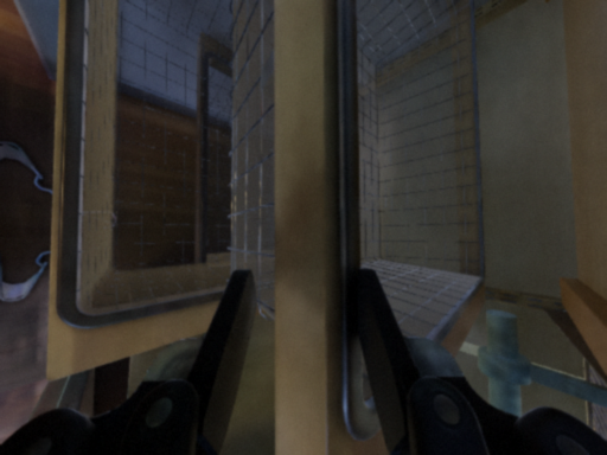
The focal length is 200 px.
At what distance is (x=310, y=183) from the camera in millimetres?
81

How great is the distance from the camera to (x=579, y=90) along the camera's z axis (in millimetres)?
294

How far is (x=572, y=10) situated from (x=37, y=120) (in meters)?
1.229

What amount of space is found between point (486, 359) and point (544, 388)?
350 millimetres

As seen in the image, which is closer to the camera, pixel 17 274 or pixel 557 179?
pixel 557 179

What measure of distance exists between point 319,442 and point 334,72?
143mm

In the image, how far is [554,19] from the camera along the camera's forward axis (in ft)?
1.267

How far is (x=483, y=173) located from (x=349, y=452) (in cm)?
57.9

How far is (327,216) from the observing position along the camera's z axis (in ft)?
0.249

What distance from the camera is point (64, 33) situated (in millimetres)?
181

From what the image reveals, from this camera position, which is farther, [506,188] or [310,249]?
[506,188]

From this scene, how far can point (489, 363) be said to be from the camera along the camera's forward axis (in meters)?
0.210

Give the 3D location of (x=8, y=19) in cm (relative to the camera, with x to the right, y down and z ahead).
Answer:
(-82.6, -58.3, 56.5)

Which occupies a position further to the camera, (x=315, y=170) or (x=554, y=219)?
(x=554, y=219)

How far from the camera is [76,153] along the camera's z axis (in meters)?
0.182

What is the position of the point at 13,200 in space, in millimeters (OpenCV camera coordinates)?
(-807, -74, 561)

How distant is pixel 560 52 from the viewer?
0.379 meters
